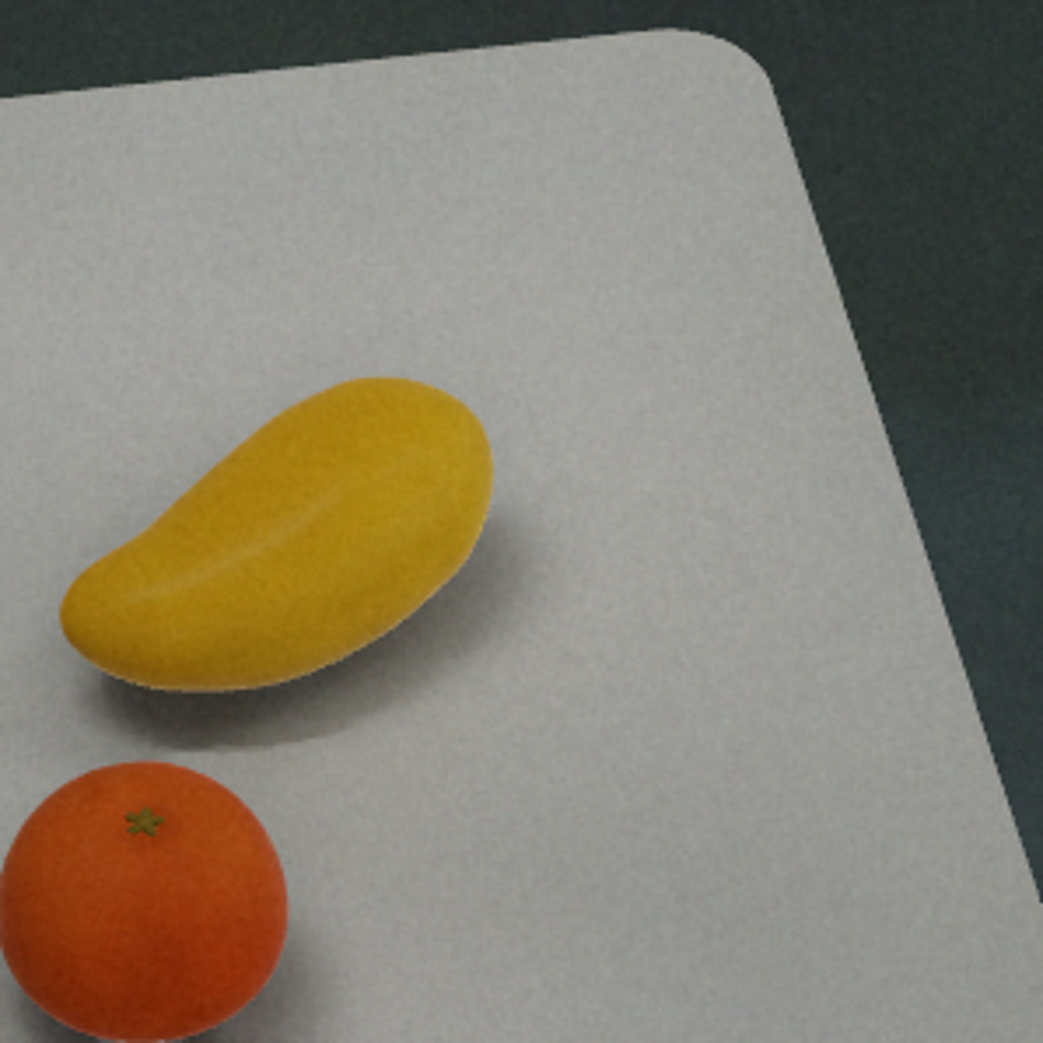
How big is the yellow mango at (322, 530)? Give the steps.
True size ≈ 12.3 cm
Endpoints: (136, 682), (472, 409)
Apparent size = √((472 - 136)² + (682 - 409)²) = 433 px
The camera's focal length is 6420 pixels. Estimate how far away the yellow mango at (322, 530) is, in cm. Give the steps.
Distance from the camera = focal length × true size / apparent size = 6420 × 12.3 / 433 = 182.4 cm
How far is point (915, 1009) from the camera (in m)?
1.698
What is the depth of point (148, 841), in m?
1.662
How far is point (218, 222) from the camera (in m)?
1.915
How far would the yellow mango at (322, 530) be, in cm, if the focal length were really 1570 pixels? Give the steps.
Distance from the camera = focal length × true size / apparent size = 1570 × 12.3 / 433 = 44.6 cm
